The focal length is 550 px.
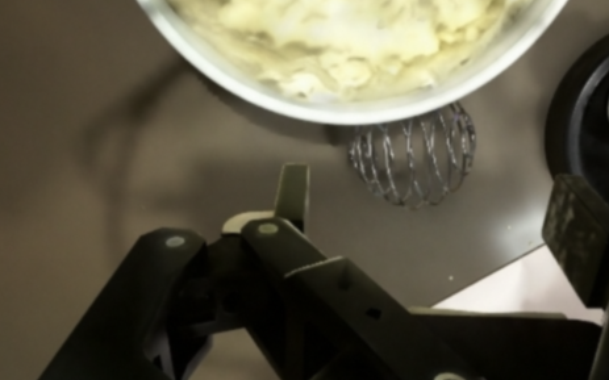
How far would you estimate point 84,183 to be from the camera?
0.27m

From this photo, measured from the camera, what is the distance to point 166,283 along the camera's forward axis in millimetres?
100

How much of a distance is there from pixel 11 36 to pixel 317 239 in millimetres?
166

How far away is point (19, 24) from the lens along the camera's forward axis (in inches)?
10.18

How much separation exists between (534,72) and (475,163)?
0.05 meters

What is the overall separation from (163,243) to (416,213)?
0.575 feet

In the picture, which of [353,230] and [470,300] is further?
[470,300]

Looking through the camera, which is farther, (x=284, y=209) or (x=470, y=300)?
(x=470, y=300)

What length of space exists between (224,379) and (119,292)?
8.32 inches

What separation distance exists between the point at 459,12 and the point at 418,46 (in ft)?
0.06

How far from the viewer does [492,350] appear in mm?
87

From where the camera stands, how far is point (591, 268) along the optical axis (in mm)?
130

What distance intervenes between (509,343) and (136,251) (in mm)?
72

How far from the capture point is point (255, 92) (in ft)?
0.62

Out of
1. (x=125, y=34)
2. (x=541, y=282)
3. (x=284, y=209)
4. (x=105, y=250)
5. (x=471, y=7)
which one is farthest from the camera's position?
(x=541, y=282)

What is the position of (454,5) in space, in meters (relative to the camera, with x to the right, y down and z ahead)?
(0.053, -0.065, 0.194)

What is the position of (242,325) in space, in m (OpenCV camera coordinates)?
(-0.013, 0.030, 0.120)

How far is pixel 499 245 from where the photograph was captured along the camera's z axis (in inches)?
10.50

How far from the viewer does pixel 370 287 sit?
0.09 metres

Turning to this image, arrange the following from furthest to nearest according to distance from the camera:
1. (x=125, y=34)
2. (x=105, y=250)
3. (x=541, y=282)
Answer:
(x=541, y=282)
(x=105, y=250)
(x=125, y=34)

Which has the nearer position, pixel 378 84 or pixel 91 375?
pixel 91 375

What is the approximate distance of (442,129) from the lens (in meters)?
0.26

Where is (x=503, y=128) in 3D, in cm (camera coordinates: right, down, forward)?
(9.4, -2.9, 25.5)
